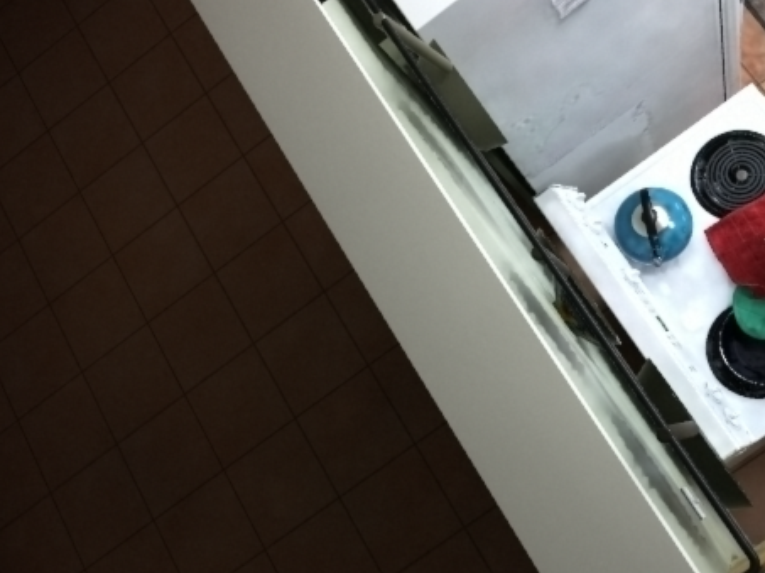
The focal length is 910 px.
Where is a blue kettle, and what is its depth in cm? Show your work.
Pixel: (671, 242)
Endpoints: (613, 227), (692, 227)
Size in pixels = 692 − 613 = 79 px
True size ≈ 19.7 cm
Distance = focal length × true size ÷ size in pixels = 910 × 19.7 ÷ 79 = 226.9 cm
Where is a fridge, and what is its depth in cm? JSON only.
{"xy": [735, 14], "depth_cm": 250.1}
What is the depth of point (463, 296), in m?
1.132
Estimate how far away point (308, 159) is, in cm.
122.3
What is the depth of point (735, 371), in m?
2.211
